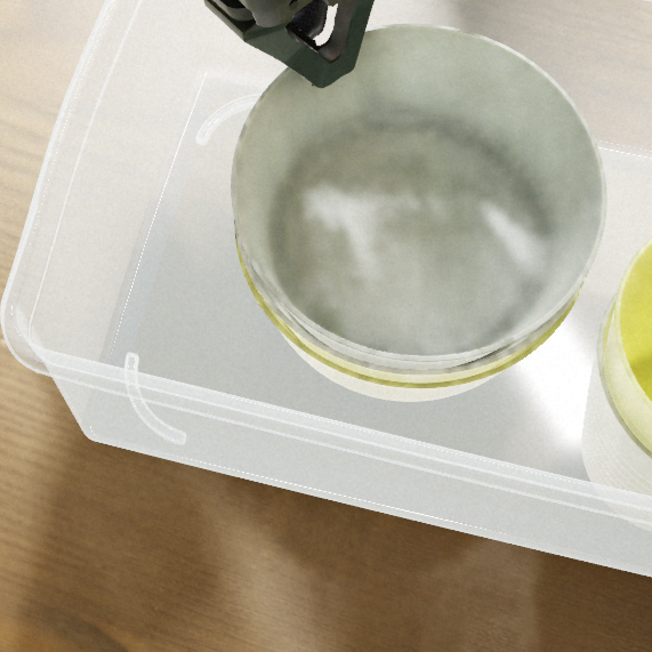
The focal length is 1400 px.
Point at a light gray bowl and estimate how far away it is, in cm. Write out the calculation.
Position in the image: (378, 185)
Endpoints: (258, 274), (582, 115)
Size in the image = sqrt((582 - 258)^2 + (274 - 115)^2) = 361 px
Actual size: about 11.8 cm
Distance from the camera = focal length * actual size / size in the image = 1400 * 11.8 / 361 = 45.8 cm
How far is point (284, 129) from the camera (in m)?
0.479
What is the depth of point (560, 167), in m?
0.471
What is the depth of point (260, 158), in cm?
46.9
